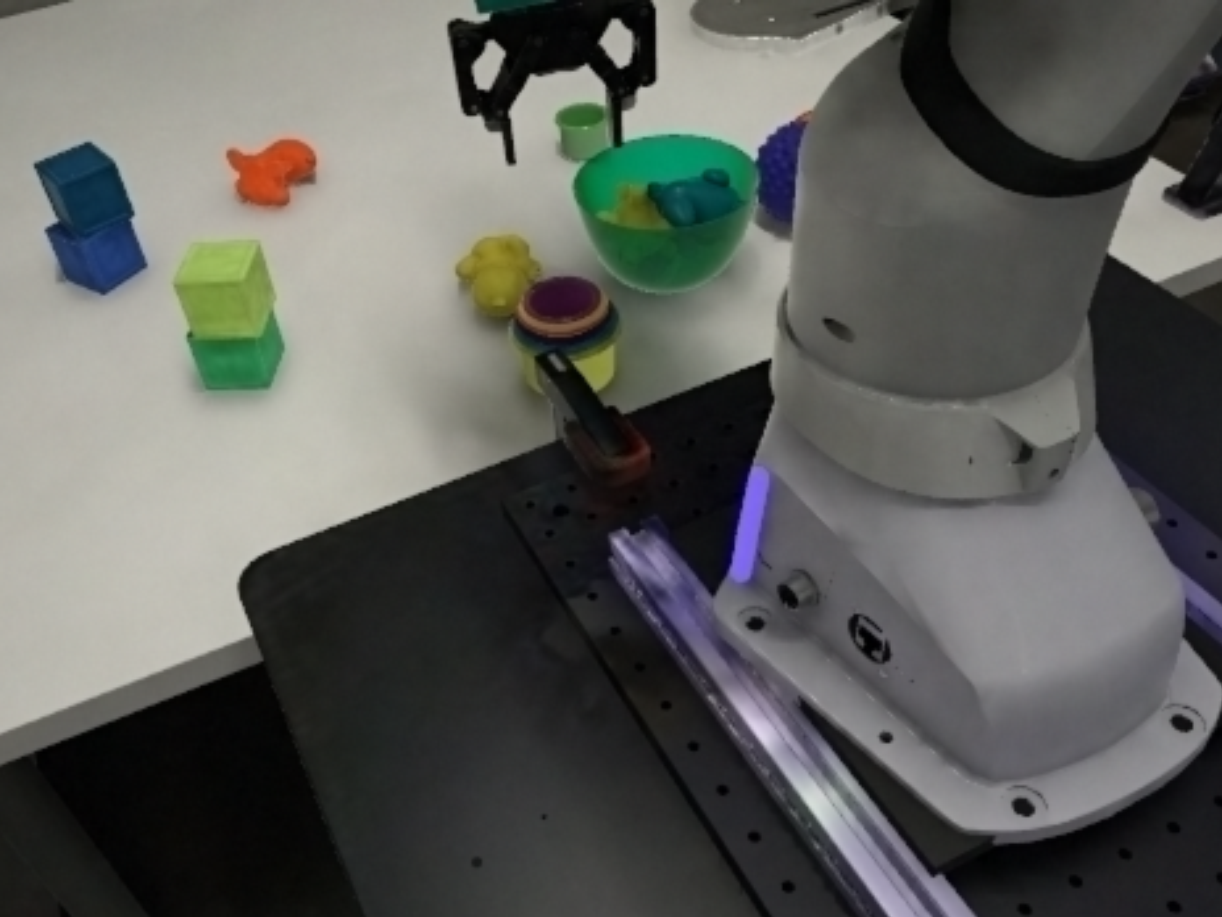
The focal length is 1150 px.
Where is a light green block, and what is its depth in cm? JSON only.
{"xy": [219, 306], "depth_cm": 85.9}
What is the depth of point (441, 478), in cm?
83.2
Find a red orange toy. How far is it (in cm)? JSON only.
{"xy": [259, 183], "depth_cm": 110.9}
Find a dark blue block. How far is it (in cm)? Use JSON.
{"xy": [77, 185], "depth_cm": 97.8}
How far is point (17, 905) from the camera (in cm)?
116.1
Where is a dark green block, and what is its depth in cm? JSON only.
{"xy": [256, 367], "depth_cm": 90.6}
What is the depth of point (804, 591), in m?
0.484
